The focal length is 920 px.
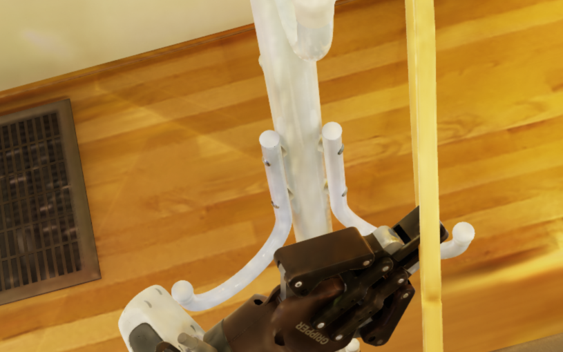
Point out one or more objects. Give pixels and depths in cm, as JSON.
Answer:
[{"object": "white coat rack", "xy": [293, 36], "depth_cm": 42.3}, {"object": "wooden clothes hanger", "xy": [428, 231], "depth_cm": 54.8}]

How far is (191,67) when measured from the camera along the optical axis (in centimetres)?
212.5

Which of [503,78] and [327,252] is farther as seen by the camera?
[503,78]

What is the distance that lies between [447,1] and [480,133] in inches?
14.00

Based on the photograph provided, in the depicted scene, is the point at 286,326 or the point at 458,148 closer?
the point at 286,326

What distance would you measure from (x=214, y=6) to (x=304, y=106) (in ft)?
4.763

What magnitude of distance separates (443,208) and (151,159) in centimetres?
64.0

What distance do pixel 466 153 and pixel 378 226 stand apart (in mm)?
249

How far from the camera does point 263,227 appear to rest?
1.919m

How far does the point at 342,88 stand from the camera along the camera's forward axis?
2055 mm

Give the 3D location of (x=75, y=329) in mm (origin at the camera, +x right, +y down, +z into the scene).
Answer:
(-416, 311, 1862)

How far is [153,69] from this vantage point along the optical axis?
2135 millimetres

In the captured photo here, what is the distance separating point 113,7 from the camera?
200.2cm

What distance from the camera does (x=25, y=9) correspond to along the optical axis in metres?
1.941

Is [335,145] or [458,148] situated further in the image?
[458,148]

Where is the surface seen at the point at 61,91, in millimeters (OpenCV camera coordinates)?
(-509, -195, 2135)

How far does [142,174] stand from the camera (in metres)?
2.010

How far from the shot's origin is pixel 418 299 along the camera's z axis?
71.25 inches
